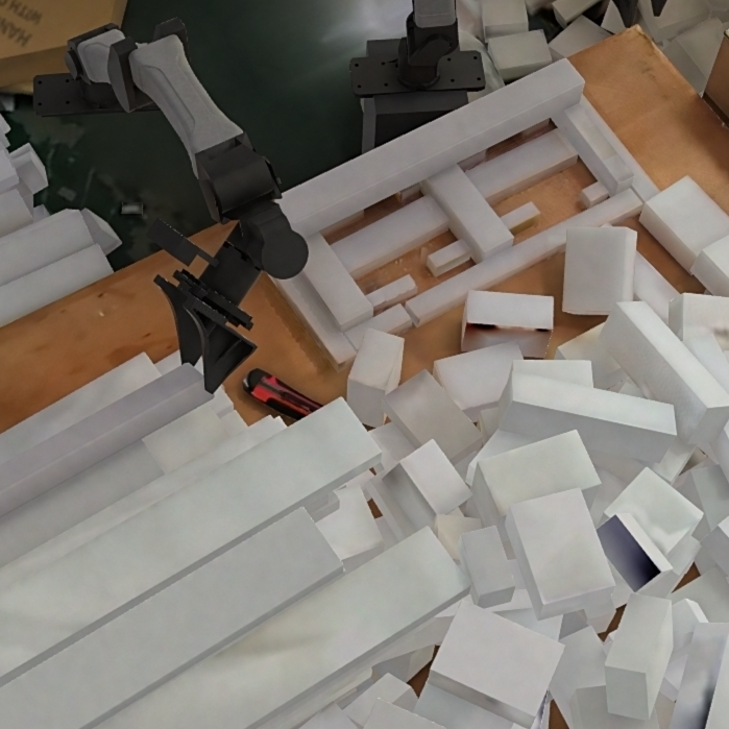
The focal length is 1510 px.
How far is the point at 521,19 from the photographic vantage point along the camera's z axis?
121.14 inches

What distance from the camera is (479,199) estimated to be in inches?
83.44

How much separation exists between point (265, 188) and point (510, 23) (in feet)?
4.823

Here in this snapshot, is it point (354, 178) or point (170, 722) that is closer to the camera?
point (170, 722)

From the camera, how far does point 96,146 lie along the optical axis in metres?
2.992

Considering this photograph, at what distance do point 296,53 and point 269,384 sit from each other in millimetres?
1292

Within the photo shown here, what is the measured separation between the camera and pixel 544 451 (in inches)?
64.67

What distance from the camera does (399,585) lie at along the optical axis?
5.079 feet

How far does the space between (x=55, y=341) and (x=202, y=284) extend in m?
0.395

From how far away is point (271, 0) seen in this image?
10.435 ft

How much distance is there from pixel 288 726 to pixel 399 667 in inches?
10.39

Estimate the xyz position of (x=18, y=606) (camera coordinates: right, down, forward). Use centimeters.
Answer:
(-35.4, 24.7, 154.3)

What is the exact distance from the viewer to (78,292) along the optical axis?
2.085 meters

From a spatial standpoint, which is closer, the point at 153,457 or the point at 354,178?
the point at 153,457

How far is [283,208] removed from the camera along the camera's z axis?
2043 mm

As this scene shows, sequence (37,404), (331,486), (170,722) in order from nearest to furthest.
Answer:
(170,722) < (331,486) < (37,404)

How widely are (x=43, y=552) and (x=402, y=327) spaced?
617 mm

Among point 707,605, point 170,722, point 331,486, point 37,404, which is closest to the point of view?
point 170,722

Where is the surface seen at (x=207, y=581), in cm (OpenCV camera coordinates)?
(-16.0, 22.0, 153.1)

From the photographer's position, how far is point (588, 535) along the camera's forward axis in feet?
5.121

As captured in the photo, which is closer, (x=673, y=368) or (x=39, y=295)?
(x=673, y=368)

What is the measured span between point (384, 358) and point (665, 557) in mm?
452

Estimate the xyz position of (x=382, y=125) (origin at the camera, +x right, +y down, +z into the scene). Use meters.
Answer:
(0.027, -0.357, 2.272)
